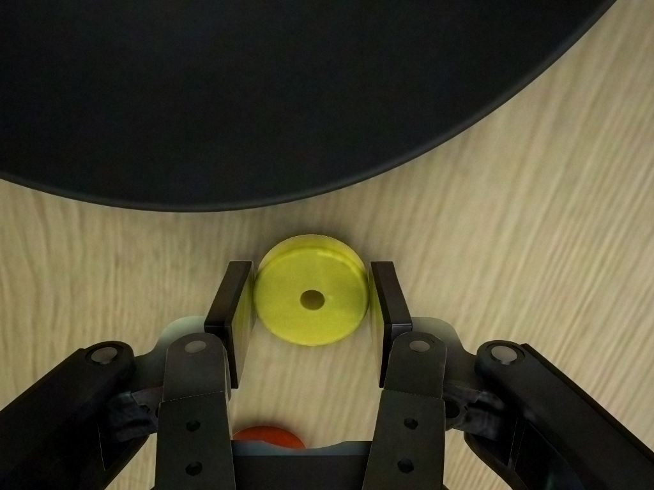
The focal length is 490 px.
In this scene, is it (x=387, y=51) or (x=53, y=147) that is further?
(x=387, y=51)

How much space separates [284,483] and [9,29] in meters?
0.11

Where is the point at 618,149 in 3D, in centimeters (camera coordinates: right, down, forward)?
(9.1, -3.0, 15.4)

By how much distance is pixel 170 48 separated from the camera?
12.8 centimetres

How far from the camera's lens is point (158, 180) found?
95 mm

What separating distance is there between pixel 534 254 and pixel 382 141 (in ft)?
0.33

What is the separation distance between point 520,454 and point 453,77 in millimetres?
77

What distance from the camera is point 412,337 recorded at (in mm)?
119

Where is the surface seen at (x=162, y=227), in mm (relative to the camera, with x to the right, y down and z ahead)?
(-55, -6, 164)

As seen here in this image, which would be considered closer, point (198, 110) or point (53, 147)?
point (53, 147)

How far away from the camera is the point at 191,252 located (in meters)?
0.17

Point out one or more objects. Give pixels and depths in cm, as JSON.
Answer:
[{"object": "yellow disc", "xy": [341, 312], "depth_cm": 15.4}]

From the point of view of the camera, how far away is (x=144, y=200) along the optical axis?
0.09m

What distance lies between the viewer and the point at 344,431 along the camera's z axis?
207mm

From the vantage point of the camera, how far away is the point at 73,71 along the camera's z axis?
0.379ft

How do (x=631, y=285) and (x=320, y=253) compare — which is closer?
(x=320, y=253)

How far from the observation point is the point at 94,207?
0.16 metres

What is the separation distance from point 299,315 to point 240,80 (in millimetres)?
71
